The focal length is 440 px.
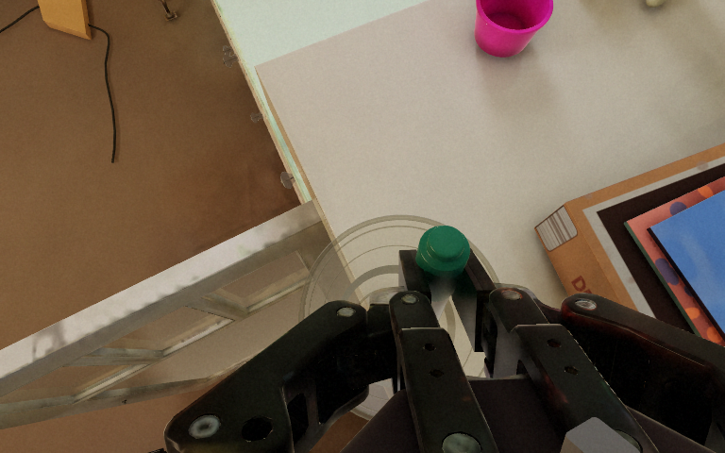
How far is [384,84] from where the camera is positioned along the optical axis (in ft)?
1.138

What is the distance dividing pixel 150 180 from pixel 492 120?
142.6cm

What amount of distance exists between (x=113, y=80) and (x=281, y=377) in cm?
185.5

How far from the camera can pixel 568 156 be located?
0.328m

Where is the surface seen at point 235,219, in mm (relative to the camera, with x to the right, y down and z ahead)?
(-418, -23, 1460)

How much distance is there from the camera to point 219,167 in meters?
1.516

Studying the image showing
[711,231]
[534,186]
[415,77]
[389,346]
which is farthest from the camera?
[415,77]

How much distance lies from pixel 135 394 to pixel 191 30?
139.5 centimetres

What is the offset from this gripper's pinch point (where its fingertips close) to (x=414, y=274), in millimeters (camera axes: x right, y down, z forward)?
(-10, -3, -25)

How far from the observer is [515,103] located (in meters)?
0.342

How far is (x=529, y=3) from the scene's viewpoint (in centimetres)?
34.3

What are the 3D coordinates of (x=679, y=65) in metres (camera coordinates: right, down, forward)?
(0.251, -0.127, 0.351)

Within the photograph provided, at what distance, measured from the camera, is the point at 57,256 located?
1.429 metres

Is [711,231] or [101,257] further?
[101,257]

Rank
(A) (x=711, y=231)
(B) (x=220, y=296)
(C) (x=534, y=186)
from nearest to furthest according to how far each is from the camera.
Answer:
(A) (x=711, y=231) < (C) (x=534, y=186) < (B) (x=220, y=296)

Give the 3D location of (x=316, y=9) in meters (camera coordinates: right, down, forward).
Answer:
(-0.065, -0.306, 0.626)

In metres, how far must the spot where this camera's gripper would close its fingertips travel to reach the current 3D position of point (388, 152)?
0.174

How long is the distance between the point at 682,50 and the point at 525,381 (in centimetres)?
38.2

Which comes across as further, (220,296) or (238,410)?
(220,296)

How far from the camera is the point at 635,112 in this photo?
33.9cm

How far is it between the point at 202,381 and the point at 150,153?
843mm

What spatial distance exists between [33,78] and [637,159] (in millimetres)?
1979

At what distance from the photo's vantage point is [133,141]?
60.95 inches

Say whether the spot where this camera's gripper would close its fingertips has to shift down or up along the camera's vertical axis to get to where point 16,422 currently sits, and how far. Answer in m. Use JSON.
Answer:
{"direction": "down", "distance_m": 0.225}

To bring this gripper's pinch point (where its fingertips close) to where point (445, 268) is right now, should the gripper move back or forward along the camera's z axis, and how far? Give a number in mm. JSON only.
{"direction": "back", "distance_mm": 29}

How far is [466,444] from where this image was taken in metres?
0.072

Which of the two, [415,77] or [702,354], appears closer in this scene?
[702,354]
